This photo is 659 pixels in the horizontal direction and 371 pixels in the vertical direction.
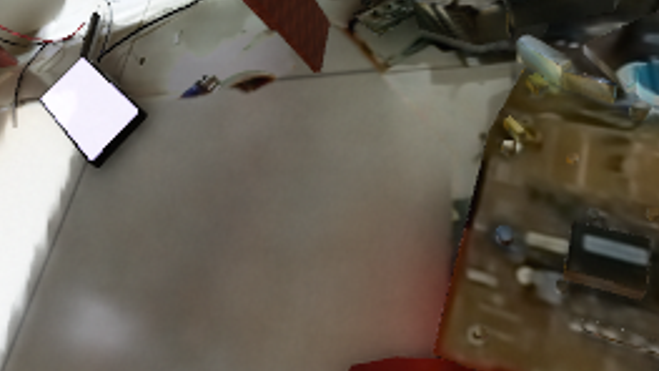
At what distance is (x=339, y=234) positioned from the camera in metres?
0.385

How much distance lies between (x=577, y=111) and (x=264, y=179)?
0.234 metres

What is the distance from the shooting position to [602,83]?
1.080 ft

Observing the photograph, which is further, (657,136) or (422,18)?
(422,18)

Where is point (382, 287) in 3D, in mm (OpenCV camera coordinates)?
(33, 65, 360)

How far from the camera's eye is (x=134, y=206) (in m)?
0.461

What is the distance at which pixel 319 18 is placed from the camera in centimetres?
45.2

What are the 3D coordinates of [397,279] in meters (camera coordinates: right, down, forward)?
(0.043, 0.060, 0.359)

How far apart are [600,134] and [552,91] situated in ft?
0.141

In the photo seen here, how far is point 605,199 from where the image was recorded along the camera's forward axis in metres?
0.311

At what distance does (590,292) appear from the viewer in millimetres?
290

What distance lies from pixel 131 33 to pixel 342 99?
0.295 meters

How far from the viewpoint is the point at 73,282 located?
44.9 cm

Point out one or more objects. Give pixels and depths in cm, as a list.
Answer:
- circuit board (607, 239): 28.5 cm

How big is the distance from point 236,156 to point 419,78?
169mm

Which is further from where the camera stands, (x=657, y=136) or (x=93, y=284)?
(x=93, y=284)

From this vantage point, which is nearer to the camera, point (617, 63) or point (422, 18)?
point (617, 63)

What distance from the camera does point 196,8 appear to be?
21.76 inches
